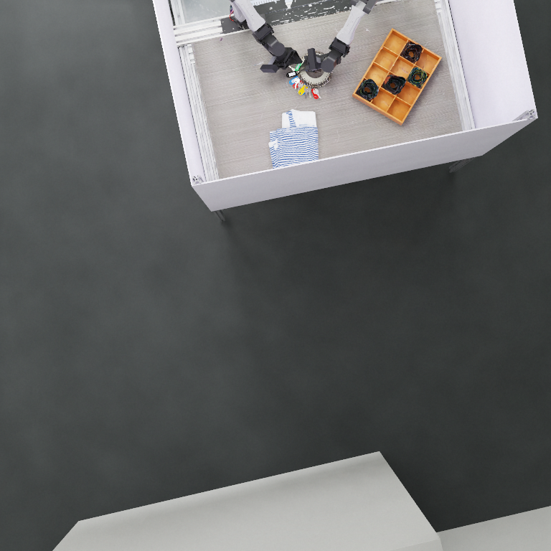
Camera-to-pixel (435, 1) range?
From the viewpoint of this photo, pixel (435, 1) is 14.8 feet away.
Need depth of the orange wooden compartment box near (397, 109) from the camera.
The scene depth at the orange wooden compartment box near (397, 109) is 14.7 feet.
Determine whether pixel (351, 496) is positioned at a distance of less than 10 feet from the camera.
no
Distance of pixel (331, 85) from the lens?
Pixel (331, 85) appears at a camera distance of 14.7 feet.
